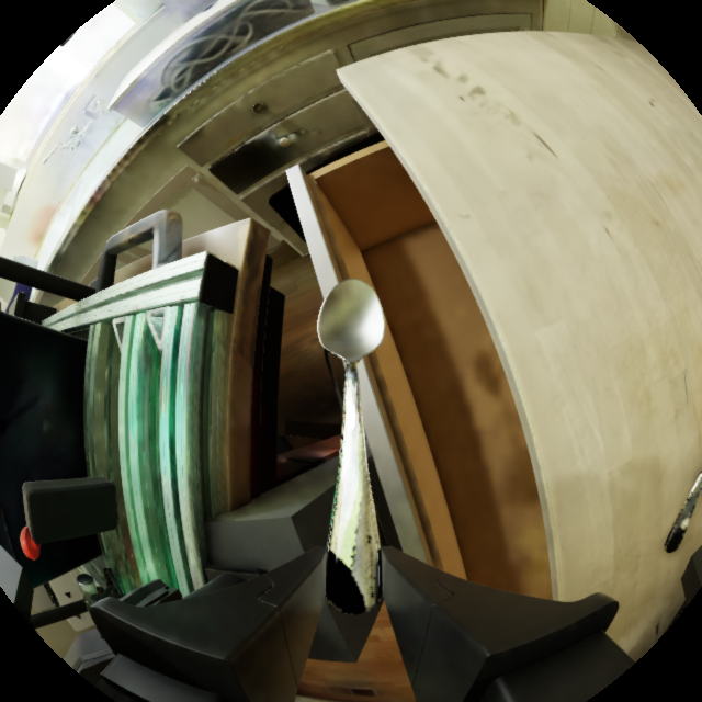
Depth estimate for the silver spoon seen at x=348, y=566, please. Measure in inches. A rough figure will do.
3 inches
From the camera, how far is the spot at x=237, y=313? Measure in inches. A rough figure will do.
9 inches
the spot at x=365, y=224 or the spot at x=32, y=361 nearer to camera
the spot at x=32, y=361
How far does the spot at x=343, y=269 lie from the point of view of this shot? Measure in inches. A rough figure will do.
10 inches
